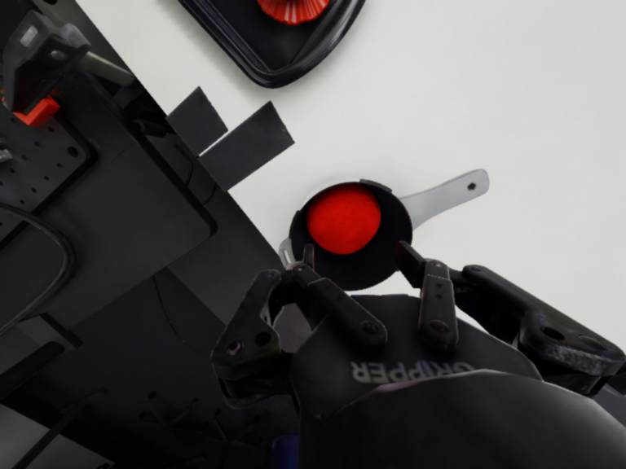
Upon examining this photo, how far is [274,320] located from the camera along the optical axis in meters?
0.108

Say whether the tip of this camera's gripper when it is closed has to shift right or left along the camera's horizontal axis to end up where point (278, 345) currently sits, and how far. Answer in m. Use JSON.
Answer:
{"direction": "left", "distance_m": 0.048}

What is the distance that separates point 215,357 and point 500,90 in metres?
0.329

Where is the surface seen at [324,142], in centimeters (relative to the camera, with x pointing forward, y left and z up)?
(22.2, -1.3, 10.7)

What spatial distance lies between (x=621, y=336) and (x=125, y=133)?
780mm

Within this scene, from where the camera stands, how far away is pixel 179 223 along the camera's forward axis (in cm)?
24.6

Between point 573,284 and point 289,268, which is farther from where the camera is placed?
point 573,284

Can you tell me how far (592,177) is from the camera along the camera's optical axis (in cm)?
22.7

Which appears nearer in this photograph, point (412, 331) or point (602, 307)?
point (412, 331)

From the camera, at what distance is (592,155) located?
0.218 meters

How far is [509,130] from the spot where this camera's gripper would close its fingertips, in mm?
229

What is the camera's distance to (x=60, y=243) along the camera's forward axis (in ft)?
0.775

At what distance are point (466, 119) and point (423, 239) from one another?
14.6cm

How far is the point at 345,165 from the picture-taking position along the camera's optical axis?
9.08 inches

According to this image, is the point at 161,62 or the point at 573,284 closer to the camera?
the point at 161,62

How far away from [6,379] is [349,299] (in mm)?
505

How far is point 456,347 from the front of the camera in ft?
0.222

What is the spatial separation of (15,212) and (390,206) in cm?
41.8

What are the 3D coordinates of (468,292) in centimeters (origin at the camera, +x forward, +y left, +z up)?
(11.0, -9.0, -3.4)

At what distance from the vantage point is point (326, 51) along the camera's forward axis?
167 millimetres

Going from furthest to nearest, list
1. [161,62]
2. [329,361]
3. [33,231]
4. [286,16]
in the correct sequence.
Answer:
[33,231] > [161,62] > [286,16] > [329,361]

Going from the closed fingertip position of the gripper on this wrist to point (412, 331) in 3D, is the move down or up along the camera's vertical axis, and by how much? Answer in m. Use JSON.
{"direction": "down", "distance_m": 0.026}

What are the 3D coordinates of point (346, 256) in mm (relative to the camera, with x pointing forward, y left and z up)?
(265, -46, -30)

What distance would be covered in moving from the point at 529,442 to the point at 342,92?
254 mm

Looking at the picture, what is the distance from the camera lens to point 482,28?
0.181 meters

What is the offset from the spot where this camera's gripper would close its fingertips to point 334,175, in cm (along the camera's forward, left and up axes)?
(6.5, 0.9, 8.6)

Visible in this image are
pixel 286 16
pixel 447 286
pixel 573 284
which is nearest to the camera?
pixel 447 286
